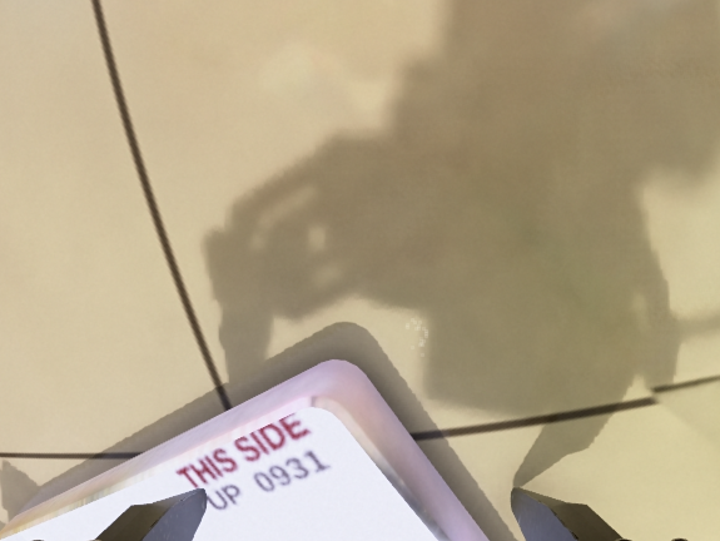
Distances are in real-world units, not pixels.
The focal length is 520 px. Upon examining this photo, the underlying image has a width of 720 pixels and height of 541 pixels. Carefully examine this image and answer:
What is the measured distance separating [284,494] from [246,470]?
14 millimetres

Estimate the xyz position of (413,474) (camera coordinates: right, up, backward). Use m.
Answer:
(0.016, -0.061, -0.146)

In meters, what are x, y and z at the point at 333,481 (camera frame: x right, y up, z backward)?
(-0.008, -0.061, -0.140)

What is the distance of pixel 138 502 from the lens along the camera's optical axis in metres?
0.165

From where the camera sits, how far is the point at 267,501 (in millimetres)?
149

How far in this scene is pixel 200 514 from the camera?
146 mm

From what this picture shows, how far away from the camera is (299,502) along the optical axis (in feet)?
0.478

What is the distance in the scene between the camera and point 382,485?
0.448ft

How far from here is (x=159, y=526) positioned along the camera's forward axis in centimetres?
11.2

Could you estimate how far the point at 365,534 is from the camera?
144mm

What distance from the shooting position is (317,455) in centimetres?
13.8

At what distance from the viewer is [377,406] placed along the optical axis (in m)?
0.150

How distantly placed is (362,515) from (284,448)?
0.104 ft

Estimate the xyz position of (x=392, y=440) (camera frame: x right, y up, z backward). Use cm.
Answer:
(1.0, -5.0, -14.6)

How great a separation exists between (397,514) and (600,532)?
2.36 inches
